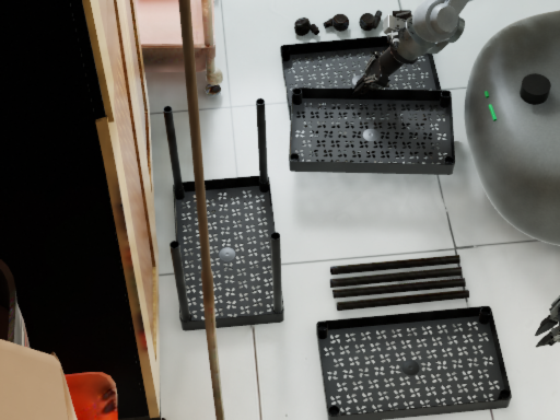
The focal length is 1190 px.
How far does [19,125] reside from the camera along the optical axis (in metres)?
1.555

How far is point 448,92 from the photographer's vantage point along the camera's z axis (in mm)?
2705

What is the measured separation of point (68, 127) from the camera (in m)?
1.567

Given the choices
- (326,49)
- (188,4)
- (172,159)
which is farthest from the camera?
(326,49)

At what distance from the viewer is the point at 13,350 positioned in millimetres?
1347

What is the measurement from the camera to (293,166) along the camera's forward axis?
261.2cm

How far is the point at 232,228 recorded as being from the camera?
2620 millimetres

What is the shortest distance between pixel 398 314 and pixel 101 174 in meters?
0.966

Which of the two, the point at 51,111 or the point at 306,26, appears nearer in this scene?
the point at 51,111

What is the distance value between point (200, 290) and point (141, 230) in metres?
0.426

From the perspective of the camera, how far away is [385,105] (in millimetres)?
2731

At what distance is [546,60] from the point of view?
2.549m

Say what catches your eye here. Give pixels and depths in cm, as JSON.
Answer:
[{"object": "black base tray", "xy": [247, 183], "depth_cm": 267.6}, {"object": "black pole", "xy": [277, 300], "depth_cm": 241.2}]

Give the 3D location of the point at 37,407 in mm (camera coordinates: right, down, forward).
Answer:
(-276, 225, 1354)

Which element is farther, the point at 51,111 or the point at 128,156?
the point at 128,156

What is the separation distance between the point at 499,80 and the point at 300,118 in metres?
0.463

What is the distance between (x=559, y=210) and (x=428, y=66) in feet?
2.057

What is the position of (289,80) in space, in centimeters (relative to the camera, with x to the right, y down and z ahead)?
(2.2, -31.3, 287.4)
